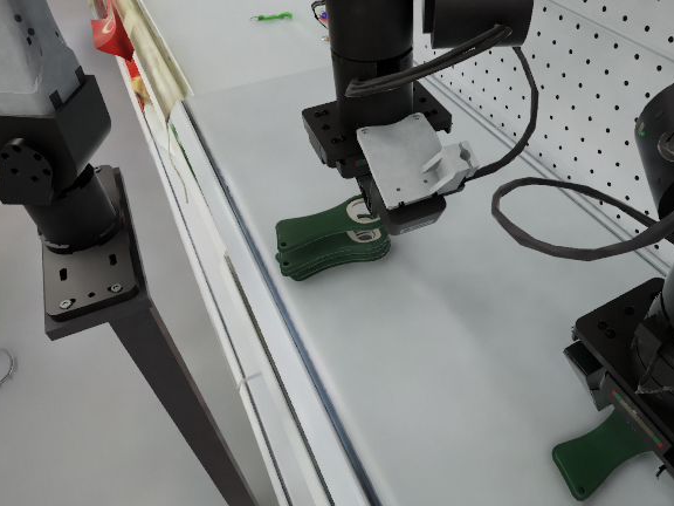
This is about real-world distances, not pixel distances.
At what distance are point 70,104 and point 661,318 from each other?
0.41 metres

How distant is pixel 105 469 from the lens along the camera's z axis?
1.26m

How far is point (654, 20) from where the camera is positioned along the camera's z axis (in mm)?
388

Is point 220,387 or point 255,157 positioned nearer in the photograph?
point 255,157

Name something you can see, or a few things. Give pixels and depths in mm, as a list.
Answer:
- green bottle opener [295, 237]: 422 mm

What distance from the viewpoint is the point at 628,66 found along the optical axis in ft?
1.39

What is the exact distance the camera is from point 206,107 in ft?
2.23

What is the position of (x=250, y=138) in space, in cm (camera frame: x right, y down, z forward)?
(-10.5, -14.1, 62.2)

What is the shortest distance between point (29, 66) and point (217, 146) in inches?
10.70

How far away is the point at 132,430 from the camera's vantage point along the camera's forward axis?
1.32 metres

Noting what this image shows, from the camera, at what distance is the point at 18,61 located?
344 millimetres

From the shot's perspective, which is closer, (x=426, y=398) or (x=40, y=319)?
(x=426, y=398)

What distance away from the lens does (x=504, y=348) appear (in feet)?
1.29

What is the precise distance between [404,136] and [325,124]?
65mm

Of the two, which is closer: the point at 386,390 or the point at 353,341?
the point at 386,390

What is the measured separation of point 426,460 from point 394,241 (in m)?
0.21

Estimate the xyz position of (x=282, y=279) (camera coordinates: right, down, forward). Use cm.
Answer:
(-4.9, 2.4, 45.9)

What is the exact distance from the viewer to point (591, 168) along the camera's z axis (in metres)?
0.50
